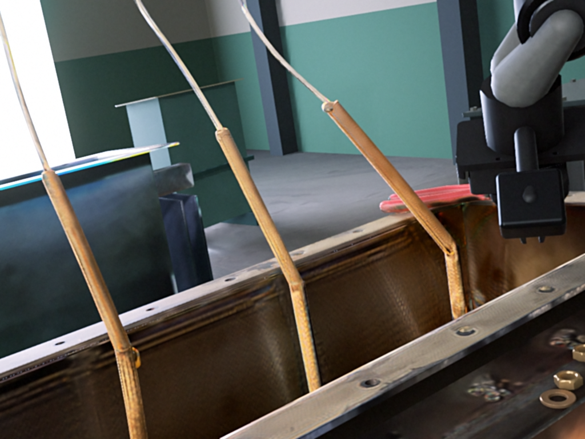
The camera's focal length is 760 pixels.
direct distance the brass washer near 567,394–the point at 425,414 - 9.6 centimetres
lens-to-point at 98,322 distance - 174.5 centimetres
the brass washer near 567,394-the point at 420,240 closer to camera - the brass washer near 567,394
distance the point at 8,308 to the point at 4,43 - 106.2 centimetres
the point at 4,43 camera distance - 66.1 centimetres
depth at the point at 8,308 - 160.4 centimetres
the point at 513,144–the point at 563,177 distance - 4.4 centimetres
